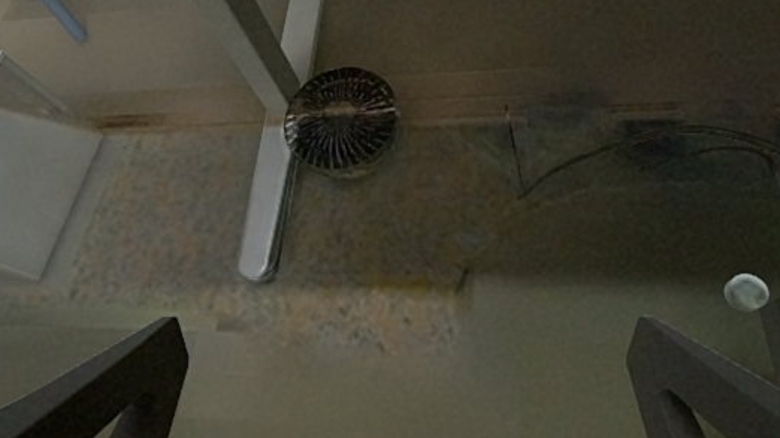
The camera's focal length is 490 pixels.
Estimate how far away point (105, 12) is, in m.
1.223
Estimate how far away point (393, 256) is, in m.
0.816
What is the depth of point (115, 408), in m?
0.084
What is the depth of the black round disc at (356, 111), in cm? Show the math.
True size ≈ 20.8 cm
Endpoints: (303, 165), (386, 82)
Apparent size = sqrt((386 - 303)^2 + (165 - 82)^2) = 117 px
Depth = focal length * true size / apparent size = 490 * 20.8 / 117 = 87.1 cm
